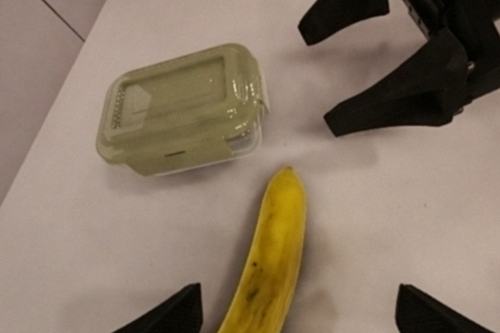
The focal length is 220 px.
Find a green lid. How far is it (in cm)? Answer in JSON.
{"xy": [222, 77], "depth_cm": 17.4}
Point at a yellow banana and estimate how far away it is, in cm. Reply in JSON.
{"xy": [260, 326], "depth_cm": 12.6}
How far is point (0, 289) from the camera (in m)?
0.210
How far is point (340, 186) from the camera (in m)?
0.186
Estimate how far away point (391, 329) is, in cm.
14.5
